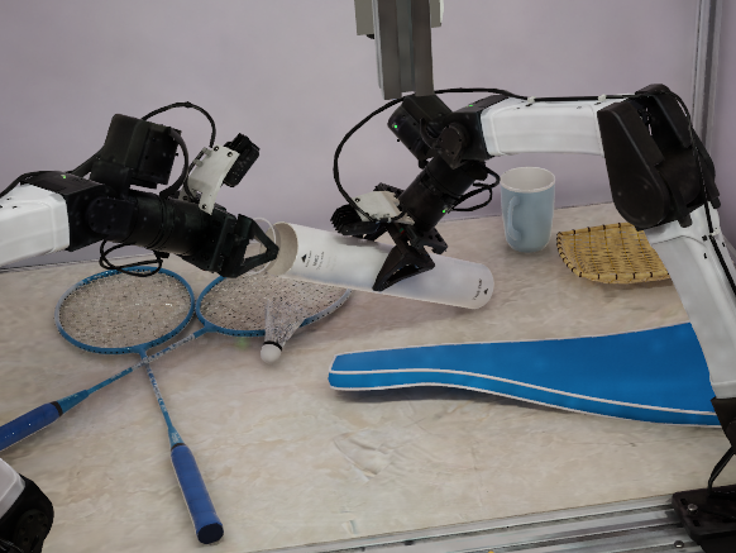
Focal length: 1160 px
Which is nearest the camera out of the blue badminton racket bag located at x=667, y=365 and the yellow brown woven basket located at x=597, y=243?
The blue badminton racket bag
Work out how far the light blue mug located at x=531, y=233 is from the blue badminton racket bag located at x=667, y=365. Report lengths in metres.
0.36 metres
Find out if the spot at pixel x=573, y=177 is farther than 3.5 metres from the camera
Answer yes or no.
No
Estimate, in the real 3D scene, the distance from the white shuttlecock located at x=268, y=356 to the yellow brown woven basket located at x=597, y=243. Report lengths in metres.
0.54 metres
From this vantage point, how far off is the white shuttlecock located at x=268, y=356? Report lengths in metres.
1.55 metres
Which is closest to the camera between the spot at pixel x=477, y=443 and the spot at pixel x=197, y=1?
The spot at pixel x=477, y=443
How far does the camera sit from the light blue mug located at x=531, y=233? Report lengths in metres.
1.75 metres
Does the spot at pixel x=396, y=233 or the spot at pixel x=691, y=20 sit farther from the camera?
The spot at pixel x=691, y=20
